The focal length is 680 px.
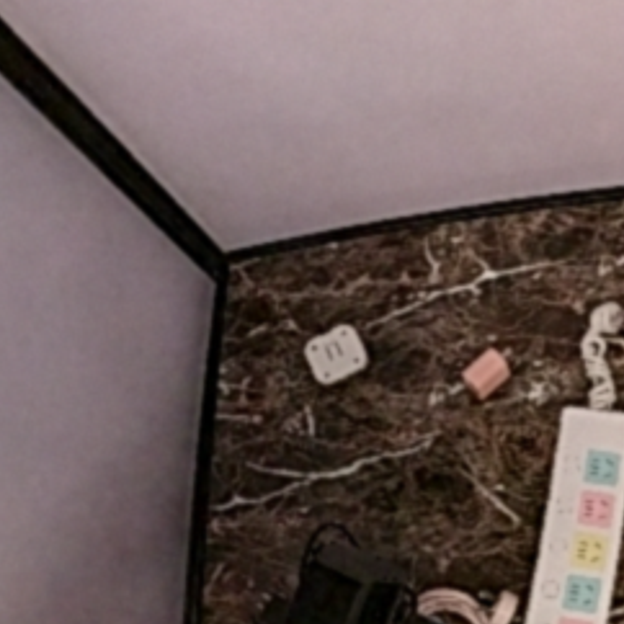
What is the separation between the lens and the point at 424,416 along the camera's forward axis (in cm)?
74.4

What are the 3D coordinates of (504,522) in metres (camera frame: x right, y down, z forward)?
(0.198, 0.212, 0.655)

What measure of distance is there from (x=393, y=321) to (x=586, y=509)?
32.5cm

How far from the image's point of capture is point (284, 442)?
79.6cm

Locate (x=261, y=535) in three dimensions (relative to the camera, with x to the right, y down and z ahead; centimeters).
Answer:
(-5.9, 25.5, 75.1)

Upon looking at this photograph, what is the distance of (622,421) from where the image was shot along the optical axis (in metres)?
0.63

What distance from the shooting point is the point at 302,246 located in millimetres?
967

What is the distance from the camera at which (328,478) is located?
0.75m

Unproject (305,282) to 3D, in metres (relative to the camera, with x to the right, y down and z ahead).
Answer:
(-0.008, -0.039, 0.894)

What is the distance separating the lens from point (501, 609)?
0.58 meters

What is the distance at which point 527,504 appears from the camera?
2.147 ft

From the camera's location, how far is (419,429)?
739 mm

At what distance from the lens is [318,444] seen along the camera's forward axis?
778 mm

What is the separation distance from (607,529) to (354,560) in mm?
326
